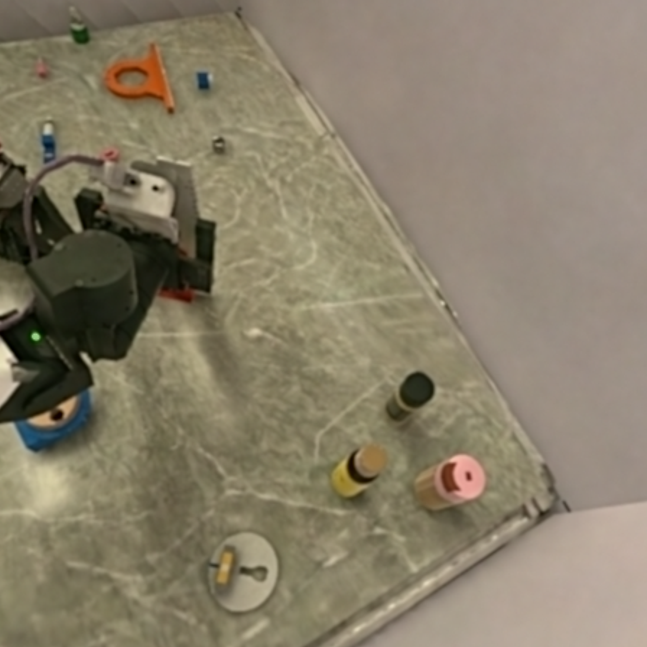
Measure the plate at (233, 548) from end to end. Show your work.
True span ≈ 7.7 cm
Edge pixels: (207, 571), (276, 571)
Span in the image = 276 − 207 = 69 px
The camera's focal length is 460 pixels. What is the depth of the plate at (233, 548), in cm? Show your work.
Depth = focal length × true span ÷ span in the image = 460 × 7.7 ÷ 69 = 51.3 cm
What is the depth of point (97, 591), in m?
0.499
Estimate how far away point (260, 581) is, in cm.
52.8
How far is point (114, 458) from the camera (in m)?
0.565
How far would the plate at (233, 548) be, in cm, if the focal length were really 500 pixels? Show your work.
Depth = focal length × true span ÷ span in the image = 500 × 7.7 ÷ 69 = 55.8 cm
